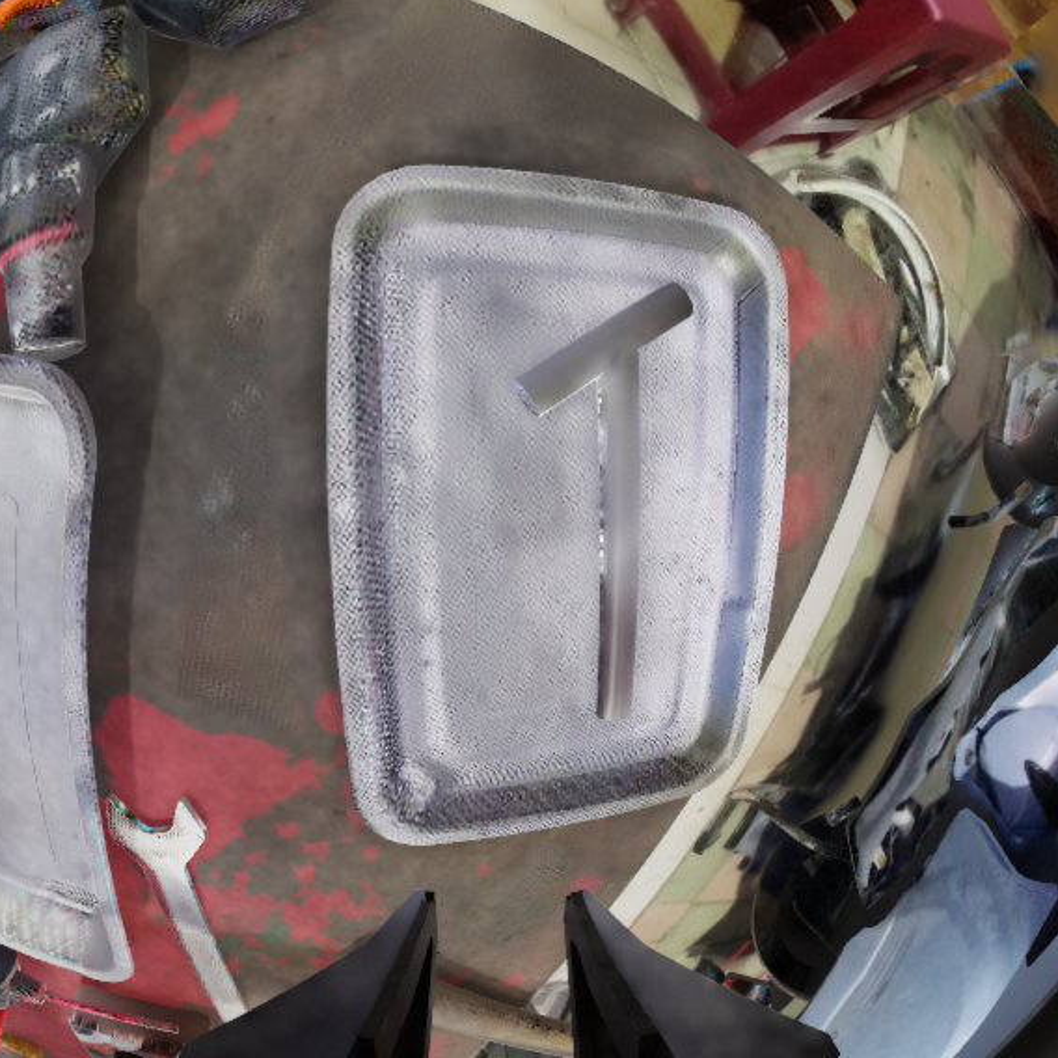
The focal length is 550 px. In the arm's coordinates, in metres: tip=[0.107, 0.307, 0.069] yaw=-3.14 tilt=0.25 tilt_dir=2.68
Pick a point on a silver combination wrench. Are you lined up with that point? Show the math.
Silver combination wrench: pixel (207, 962)
Where the gripper would land: (434, 682)
Error right in the image ≈ -0.155 m
Error up in the image ≈ -0.199 m
Image right, in the arm's axes = (cos(yaw), sin(yaw)) = (cos(-3.14), sin(-3.14)) = (-1.000, -0.002)
Image up, in the arm's axes = (-sin(yaw), cos(yaw)) = (0.002, -1.000)
Move = error right × image right + error up × image up = -0.155 × (-1.000, -0.002) + (-0.199) × (0.002, -1.000) = (0.155, 0.199) m
Goal = tip + move = (0.107, 0.307) + (0.155, 0.199) = (0.262, 0.506) m
Length of the move = √(0.155² + 0.199²) = 0.252 m
Lined up (within 0.02 m)? 0.252 ≥ 0.02, so no
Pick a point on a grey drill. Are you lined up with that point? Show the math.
Grey drill: pixel (49, 164)
Where the gripper would land: (434, 682)
Error right in the image ≈ -0.140 m
Error up in the image ≈ 0.209 m
Image right, in the arm's axes = (cos(yaw), sin(yaw)) = (cos(-3.14), sin(-3.14)) = (-1.000, -0.002)
Image up, in the arm's axes = (-sin(yaw), cos(yaw)) = (0.002, -1.000)
Move = error right × image right + error up × image up = -0.140 × (-1.000, -0.002) + 0.209 × (0.002, -1.000) = (0.140, -0.209) m
Goal = tip + move = (0.107, 0.307) + (0.140, -0.209) = (0.247, 0.098) m
Length of the move = √(0.140² + (-0.209)²) = 0.252 m
Lined up (within 0.02 m)? 0.252 ≥ 0.02, so no
